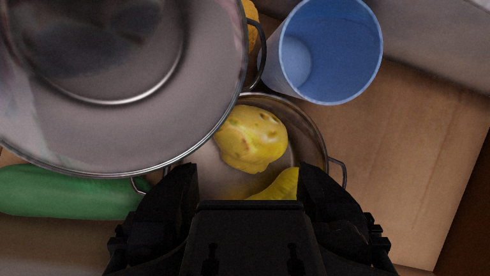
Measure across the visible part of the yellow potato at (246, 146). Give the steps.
Real size ~ 4.0 cm
Edge pixels: (232, 167), (271, 112)
Apparent size = sqrt((271 - 232)**2 + (167 - 112)**2) = 67 px
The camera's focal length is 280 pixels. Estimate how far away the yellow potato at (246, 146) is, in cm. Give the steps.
Distance from the camera = focal length * real size / apparent size = 280 * 4.0 / 67 = 16.7 cm
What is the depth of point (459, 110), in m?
0.213
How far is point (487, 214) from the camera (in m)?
0.206
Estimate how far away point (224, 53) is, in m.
0.126
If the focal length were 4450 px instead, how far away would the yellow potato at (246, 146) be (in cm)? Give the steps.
Distance from the camera = focal length * real size / apparent size = 4450 * 4.0 / 67 = 265.7 cm
